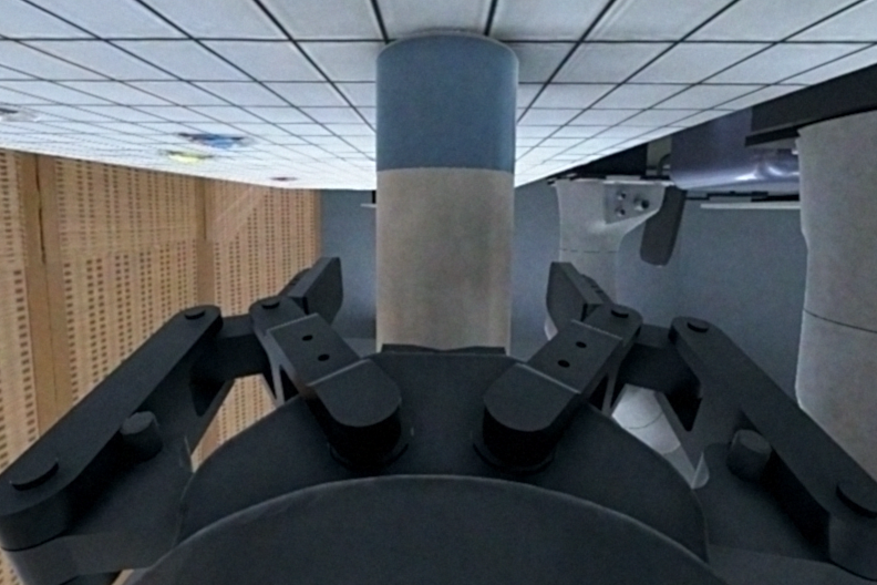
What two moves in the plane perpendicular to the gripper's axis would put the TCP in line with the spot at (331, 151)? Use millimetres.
133 mm left, 23 mm up
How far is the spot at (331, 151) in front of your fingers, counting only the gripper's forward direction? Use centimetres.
28.8 cm
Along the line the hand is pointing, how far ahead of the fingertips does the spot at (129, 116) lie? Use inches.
5.5 in
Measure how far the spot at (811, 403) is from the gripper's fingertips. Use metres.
0.320 m
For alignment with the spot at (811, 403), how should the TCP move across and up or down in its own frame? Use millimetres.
275 mm right, 141 mm down
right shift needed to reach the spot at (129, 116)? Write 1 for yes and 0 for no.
0
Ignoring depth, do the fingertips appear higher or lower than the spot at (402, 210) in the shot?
lower
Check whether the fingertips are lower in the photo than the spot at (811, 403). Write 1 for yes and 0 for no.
0
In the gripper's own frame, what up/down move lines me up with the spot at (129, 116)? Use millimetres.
62 mm up
